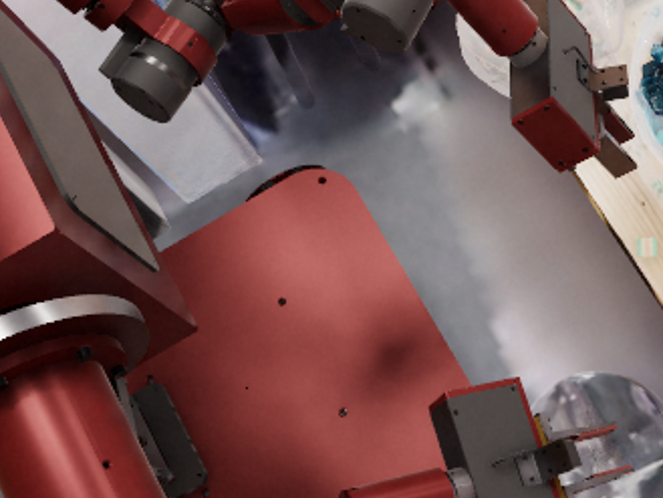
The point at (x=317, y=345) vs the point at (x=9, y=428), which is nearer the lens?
point at (x=9, y=428)
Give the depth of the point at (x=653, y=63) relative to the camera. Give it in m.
1.23
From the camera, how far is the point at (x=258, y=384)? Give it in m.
1.70
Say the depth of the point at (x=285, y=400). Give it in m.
1.69
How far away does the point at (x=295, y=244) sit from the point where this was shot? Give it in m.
1.76
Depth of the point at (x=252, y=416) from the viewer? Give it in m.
1.69
